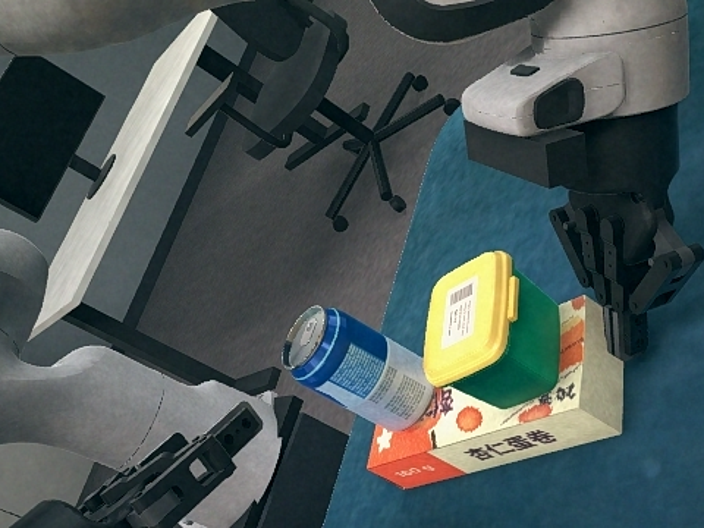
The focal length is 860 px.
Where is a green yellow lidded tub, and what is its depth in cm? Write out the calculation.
Position in the image: (486, 333)
Opposite edges: (492, 252), (492, 406)
Apparent span = 406 - 252 = 154 px
True span ≈ 10.6 cm
Distance from the camera = focal length * true span / apparent span = 860 * 10.6 / 154 = 59.2 cm
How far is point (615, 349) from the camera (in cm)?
57.5
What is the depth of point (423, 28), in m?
0.472
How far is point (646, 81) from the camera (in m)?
0.472
